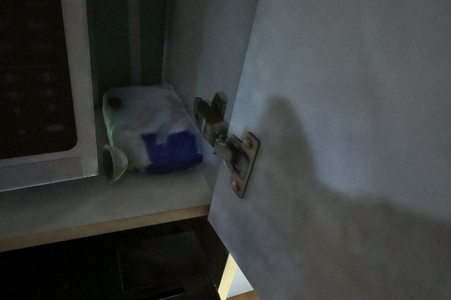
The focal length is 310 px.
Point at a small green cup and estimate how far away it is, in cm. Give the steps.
Location: (116, 169)
Edge pixels: (115, 147), (115, 181)
Apparent size = 181 − 147 = 34 px
True size ≈ 3.5 cm
Depth = focal length × true size ÷ apparent size = 310 × 3.5 ÷ 34 = 31.9 cm
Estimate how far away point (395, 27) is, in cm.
13.7
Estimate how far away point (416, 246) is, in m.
0.146
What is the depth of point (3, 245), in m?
0.269
